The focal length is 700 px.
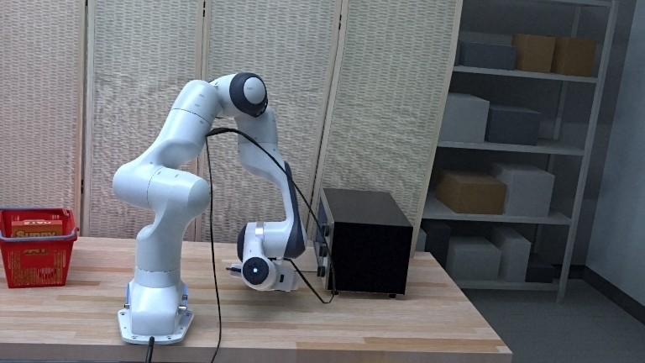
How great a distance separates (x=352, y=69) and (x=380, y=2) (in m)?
0.237

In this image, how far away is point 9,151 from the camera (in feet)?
7.613

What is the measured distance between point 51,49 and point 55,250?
2.253 feet

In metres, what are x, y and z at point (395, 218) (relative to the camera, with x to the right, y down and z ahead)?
(0.217, 0.109, 2.084)

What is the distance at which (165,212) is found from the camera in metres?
1.635

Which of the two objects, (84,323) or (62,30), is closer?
(84,323)

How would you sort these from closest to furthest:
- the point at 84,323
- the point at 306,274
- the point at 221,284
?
1. the point at 84,323
2. the point at 221,284
3. the point at 306,274

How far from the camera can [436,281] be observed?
224.6 cm

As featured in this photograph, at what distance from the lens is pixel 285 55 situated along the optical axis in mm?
2316

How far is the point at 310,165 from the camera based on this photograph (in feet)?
7.937

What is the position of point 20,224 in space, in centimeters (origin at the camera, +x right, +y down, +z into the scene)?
(-81.9, 11.7, 189.0)

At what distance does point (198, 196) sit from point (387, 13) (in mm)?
1017

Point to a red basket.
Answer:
(7, 242)

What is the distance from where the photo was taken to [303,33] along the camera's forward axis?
7.567ft

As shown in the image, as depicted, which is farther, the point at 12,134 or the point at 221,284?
the point at 12,134

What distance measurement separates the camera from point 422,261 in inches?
95.36

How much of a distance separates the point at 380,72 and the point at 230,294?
2.927 ft

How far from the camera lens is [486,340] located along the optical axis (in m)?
1.858
